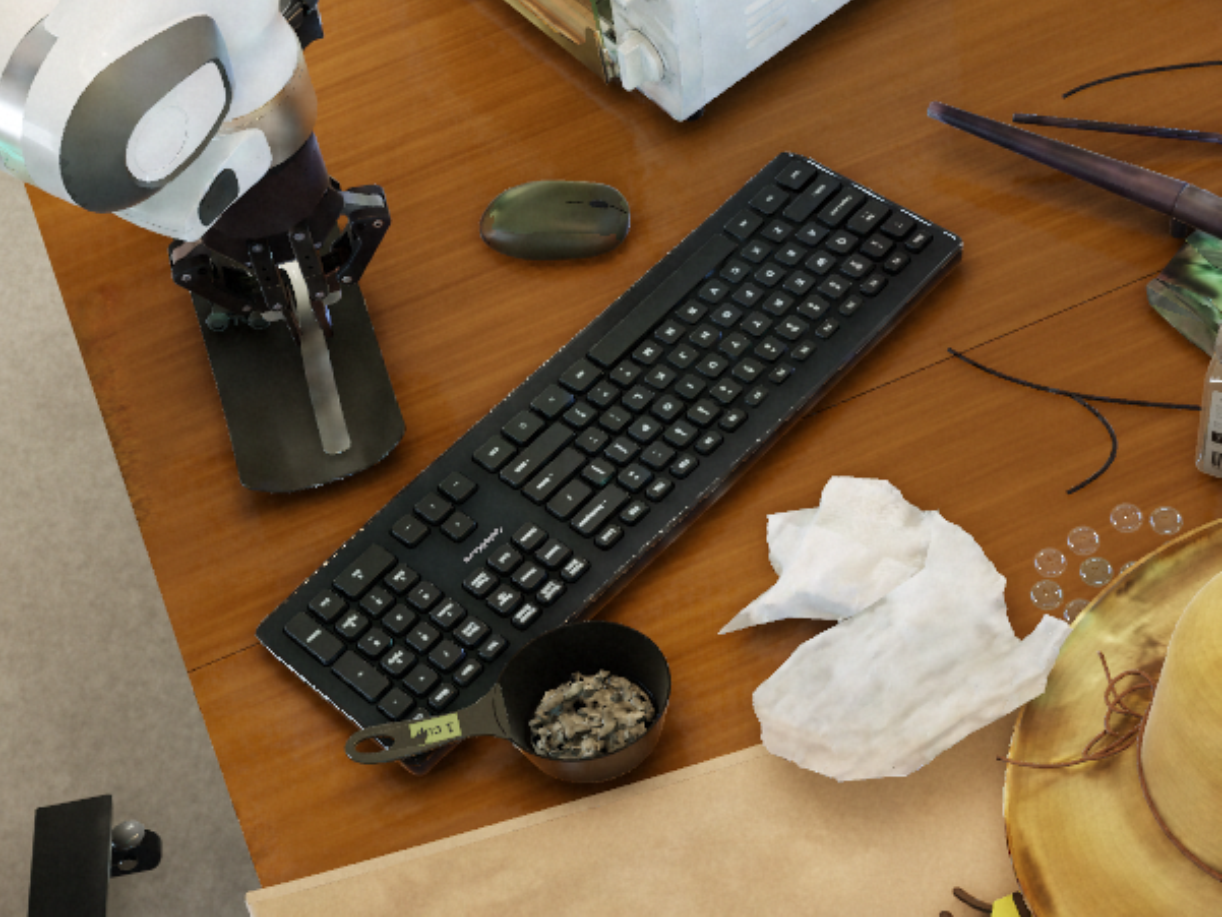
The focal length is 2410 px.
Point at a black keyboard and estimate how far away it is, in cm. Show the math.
Position in the image: (606, 438)
Edge pixels: (329, 704), (890, 199)
Size in pixels = sqrt((890 - 329)**2 + (704 - 199)**2) = 755 px
Real size ~ 44.7 cm
Distance = focal length * real size / size in pixels = 2410 * 44.7 / 755 = 142.7 cm
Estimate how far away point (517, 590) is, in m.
1.309
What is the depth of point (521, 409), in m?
1.393
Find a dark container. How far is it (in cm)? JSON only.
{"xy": [576, 694], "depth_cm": 126.3}
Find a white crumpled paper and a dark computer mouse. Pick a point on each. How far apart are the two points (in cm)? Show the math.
White crumpled paper: pixel (946, 641), depth ~ 122.6 cm
Dark computer mouse: pixel (543, 220), depth ~ 146.2 cm
Difference across the image ~ 29.8 cm
Depth difference = 146.2 - 122.6 = 23.6 cm
Distance = sqrt(difference across the image**2 + depth difference**2) = sqrt(29.8**2 + 23.6**2) = 38.0 cm
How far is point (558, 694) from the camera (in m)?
1.265
